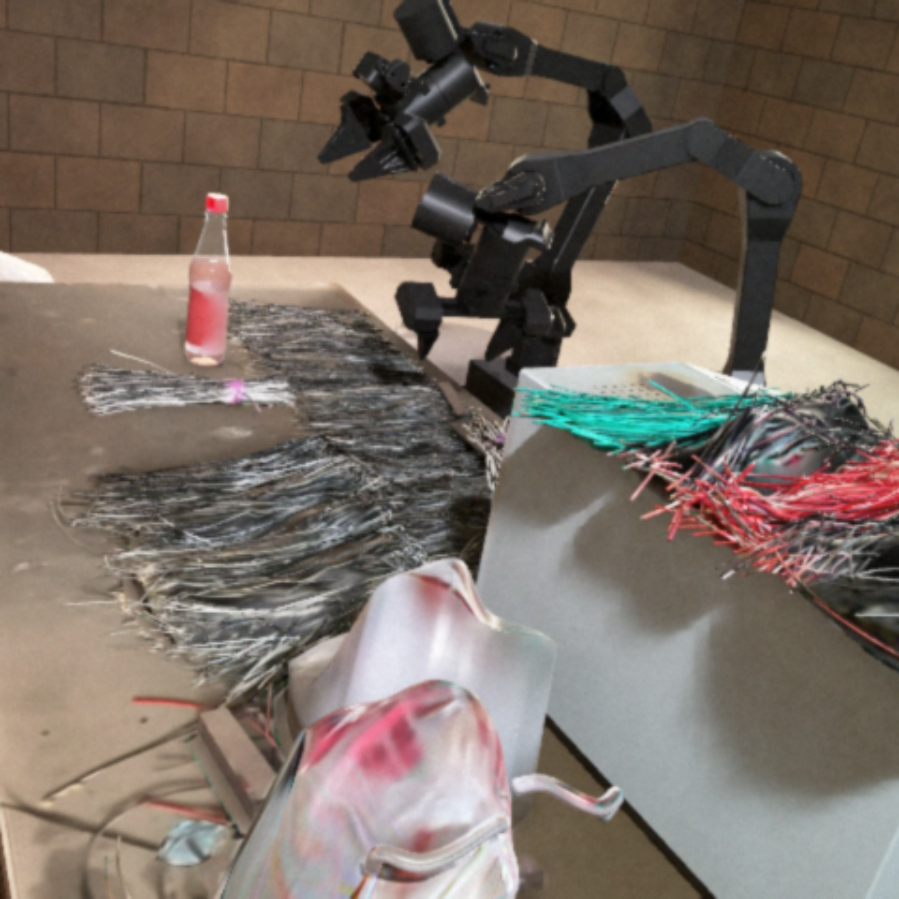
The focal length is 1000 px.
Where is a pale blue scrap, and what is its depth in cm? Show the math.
Location: (195, 845)
Edge pixels: (161, 843), (222, 843)
Apparent size = 222 - 161 = 61 px
Physical size ≈ 3.6 cm
Distance = focal length * physical size / apparent size = 1000 * 3.6 / 61 = 59.0 cm
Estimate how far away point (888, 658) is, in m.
0.462
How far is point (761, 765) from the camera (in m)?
0.588
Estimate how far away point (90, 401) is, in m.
1.137
